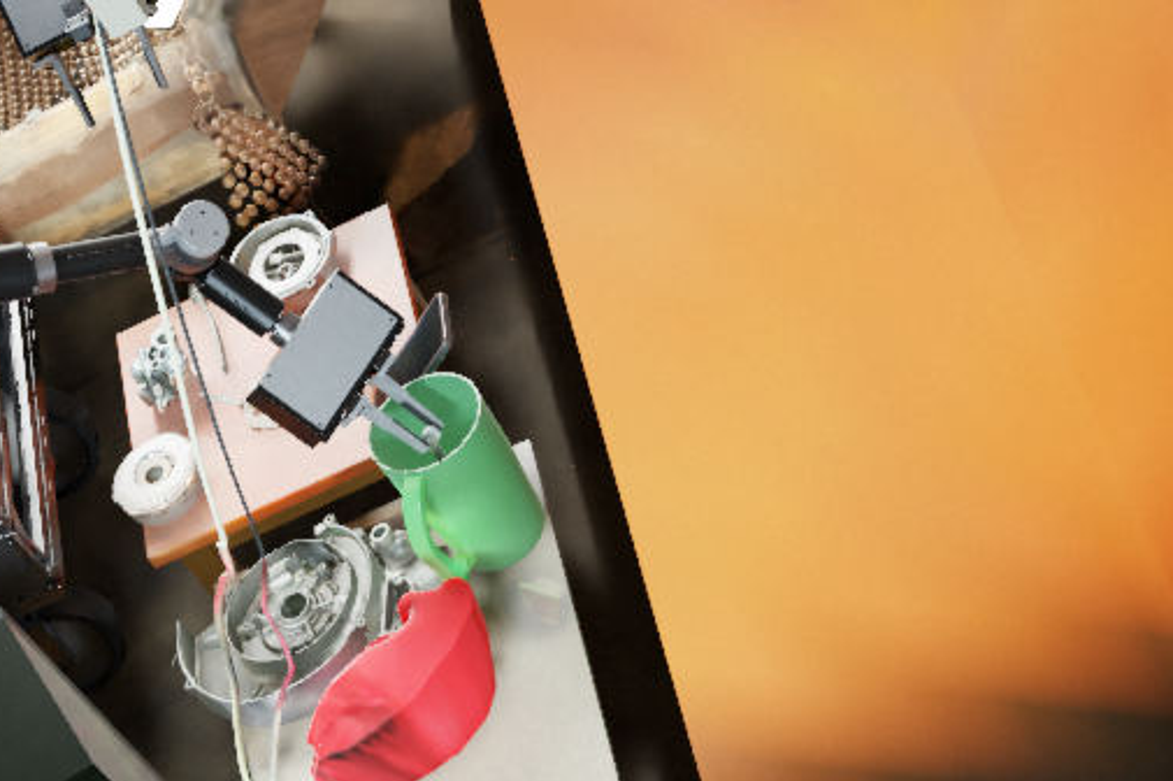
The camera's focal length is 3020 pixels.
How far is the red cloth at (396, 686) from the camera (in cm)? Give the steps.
Actual size ≈ 14.3 cm
Opposite edges: (358, 655), (466, 744)
Apparent size = sqrt((466 - 358)^2 + (744 - 655)^2) = 140 px
Depth = focal length * actual size / apparent size = 3020 * 14.3 / 140 = 308.5 cm
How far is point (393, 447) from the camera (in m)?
3.040
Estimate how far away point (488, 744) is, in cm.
297.1
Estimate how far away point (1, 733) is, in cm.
281.8
